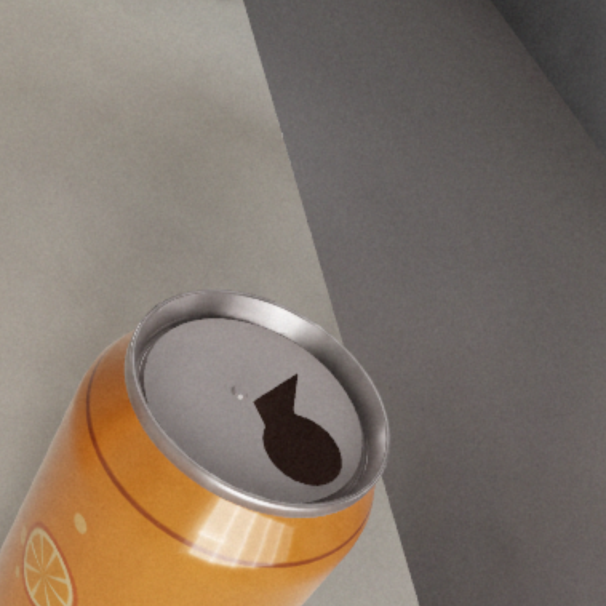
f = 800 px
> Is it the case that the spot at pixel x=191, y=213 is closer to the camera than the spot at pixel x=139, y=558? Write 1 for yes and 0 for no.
0
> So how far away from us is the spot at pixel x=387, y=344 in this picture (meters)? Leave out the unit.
1.84
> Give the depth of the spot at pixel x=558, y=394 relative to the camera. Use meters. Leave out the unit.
2.04
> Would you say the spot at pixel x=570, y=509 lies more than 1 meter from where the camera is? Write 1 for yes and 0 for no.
1
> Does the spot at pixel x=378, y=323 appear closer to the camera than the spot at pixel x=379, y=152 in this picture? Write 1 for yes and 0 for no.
1
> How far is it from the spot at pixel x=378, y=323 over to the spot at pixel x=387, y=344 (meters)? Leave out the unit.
0.07
